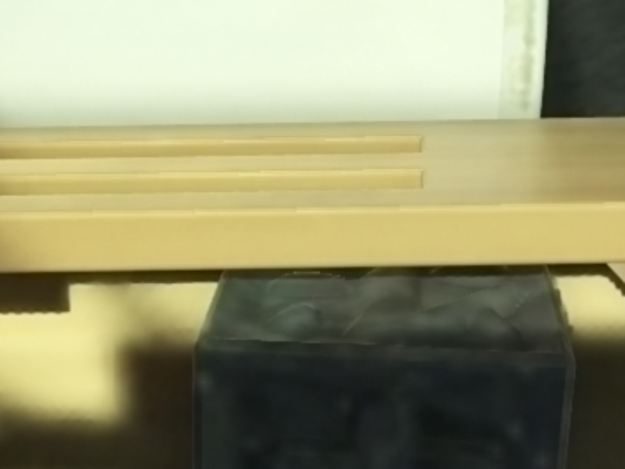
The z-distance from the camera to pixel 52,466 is 25 cm.
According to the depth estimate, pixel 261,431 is 19 cm from the camera.
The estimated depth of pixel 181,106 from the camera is 23 cm.
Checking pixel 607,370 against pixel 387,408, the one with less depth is pixel 387,408.
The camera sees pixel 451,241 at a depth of 18 cm.
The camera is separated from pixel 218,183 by 20 cm.
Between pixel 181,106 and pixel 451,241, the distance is 7 cm.
